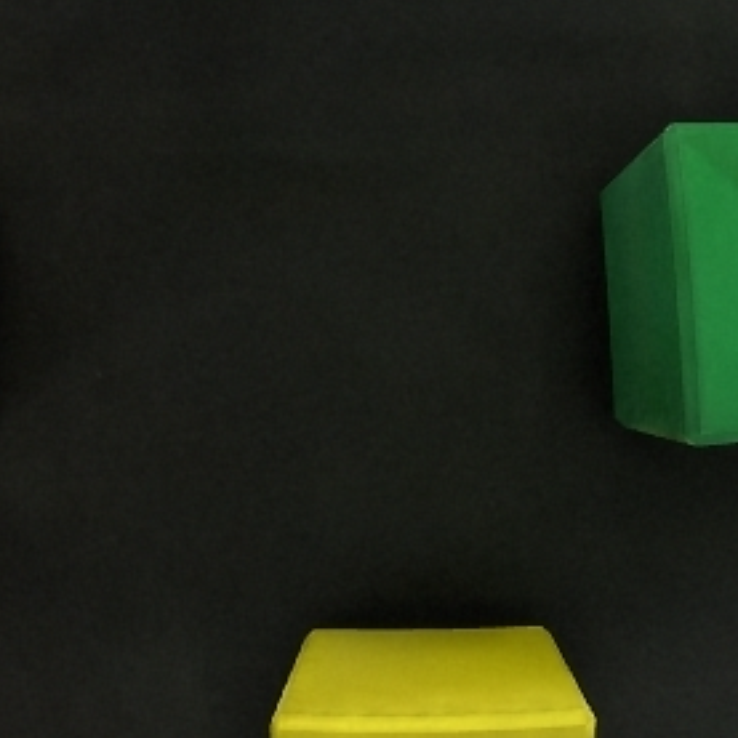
- estimated depth of point (126, 363): 17.8 centimetres
- camera-to-point (448, 507) distance: 17.4 centimetres
- Distance (point (448, 507), point (363, 163)): 7.3 centimetres
- camera range to point (718, 440): 12.2 centimetres
- point (582, 259) → point (619, 51) length: 4.7 centimetres
